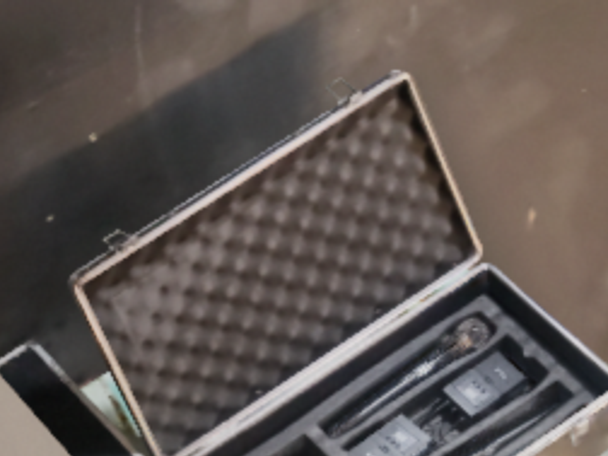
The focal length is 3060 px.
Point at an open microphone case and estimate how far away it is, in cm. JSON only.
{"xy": [310, 261], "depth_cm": 374.6}
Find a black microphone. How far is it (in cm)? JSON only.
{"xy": [447, 353], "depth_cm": 385.1}
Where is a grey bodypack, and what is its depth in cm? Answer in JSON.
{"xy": [404, 449], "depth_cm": 377.1}
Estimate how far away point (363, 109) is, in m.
3.72
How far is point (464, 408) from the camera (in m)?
3.81
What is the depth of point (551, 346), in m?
3.84
